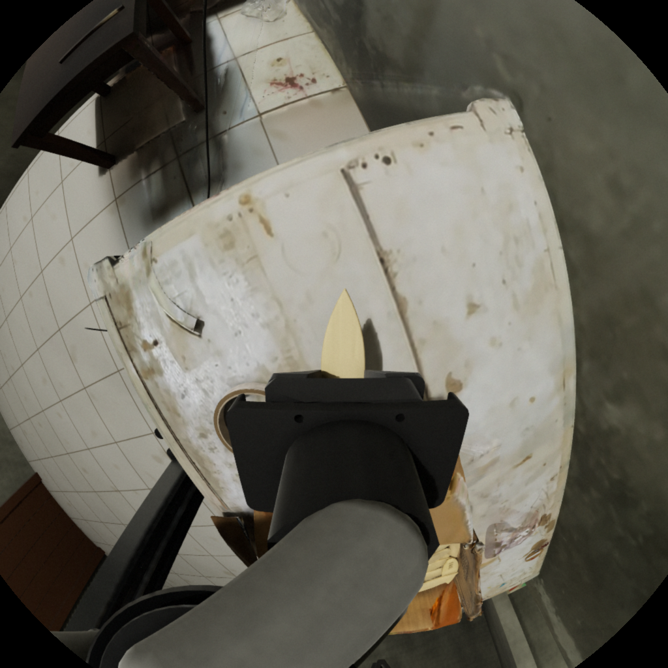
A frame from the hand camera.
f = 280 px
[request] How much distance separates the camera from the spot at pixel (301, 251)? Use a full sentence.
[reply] Looking through the camera, the spot at pixel (301, 251) is about 24.7 centimeters away.
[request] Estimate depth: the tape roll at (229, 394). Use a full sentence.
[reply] The tape roll at (229, 394) lies at roughly 26.6 centimeters from the camera.
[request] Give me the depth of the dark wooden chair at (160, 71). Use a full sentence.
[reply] The distance from the camera to the dark wooden chair at (160, 71) is 41.3 centimeters.
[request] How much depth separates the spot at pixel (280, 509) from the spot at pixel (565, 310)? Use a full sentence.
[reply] Subtracting the depth of the spot at pixel (280, 509) from that of the spot at pixel (565, 310) gives 18.4 centimeters.
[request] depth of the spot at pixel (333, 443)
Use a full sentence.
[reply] The spot at pixel (333, 443) is at a depth of 9.4 centimeters.
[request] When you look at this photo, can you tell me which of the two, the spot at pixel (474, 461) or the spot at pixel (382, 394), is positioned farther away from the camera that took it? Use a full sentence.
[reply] Looking at the spot at pixel (474, 461) and the spot at pixel (382, 394), the one further back is the spot at pixel (474, 461).
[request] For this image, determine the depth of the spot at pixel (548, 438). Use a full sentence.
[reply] In camera coordinates, the spot at pixel (548, 438) has a depth of 30.8 centimeters.
